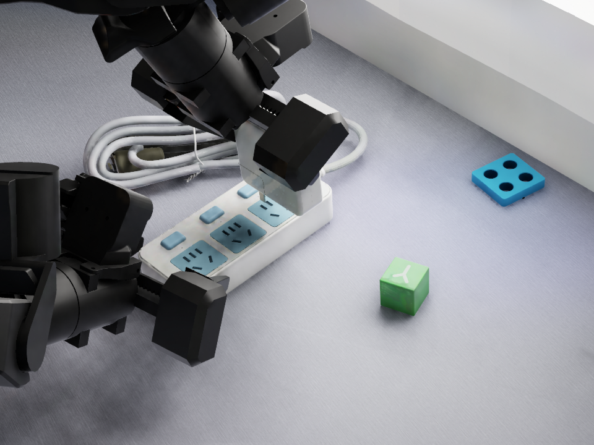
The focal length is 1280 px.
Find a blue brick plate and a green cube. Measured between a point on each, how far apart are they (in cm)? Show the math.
Blue brick plate: at (502, 171), depth ≈ 109.4 cm
Green cube: at (398, 293), depth ≈ 98.7 cm
Difference in the image plane ≈ 14.4 cm
Depth difference = 109.4 − 98.7 = 10.7 cm
Distance = √(difference in the image plane² + depth difference²) = √(14.4² + 10.7²) = 17.9 cm
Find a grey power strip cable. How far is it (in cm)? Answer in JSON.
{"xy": [354, 154], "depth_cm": 111.7}
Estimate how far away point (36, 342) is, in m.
0.817
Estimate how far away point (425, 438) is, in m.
0.907
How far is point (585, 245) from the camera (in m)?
1.030
